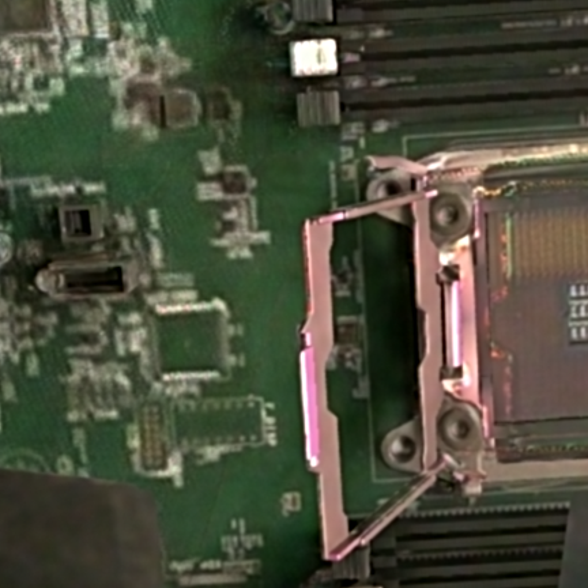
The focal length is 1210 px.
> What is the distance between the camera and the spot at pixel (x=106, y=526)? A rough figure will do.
About 7 cm.
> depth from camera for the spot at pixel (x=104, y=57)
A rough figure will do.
It's roughly 26 cm from the lens.
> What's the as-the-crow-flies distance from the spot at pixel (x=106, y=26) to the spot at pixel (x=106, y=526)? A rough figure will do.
Approximately 20 cm.
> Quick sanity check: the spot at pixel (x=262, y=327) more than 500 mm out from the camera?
No.
